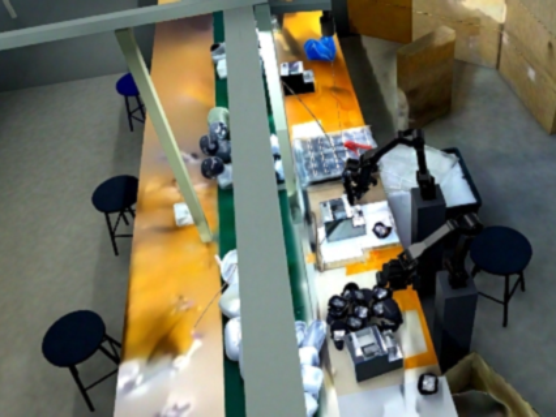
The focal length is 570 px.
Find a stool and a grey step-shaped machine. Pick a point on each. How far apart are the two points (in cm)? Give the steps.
Stool: pixel (503, 256), depth ~ 286.1 cm
Grey step-shaped machine: pixel (336, 211), depth ~ 259.7 cm
Difference across the image ~ 87.1 cm
Depth difference = 286.1 - 259.7 = 26.4 cm
Total distance = sqrt(difference across the image**2 + depth difference**2) = sqrt(87.1**2 + 26.4**2) = 91.0 cm
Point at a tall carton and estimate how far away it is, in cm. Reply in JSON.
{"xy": [433, 65], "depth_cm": 395.7}
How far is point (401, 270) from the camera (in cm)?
219.7
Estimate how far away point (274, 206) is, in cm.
129.0
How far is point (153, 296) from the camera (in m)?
2.558
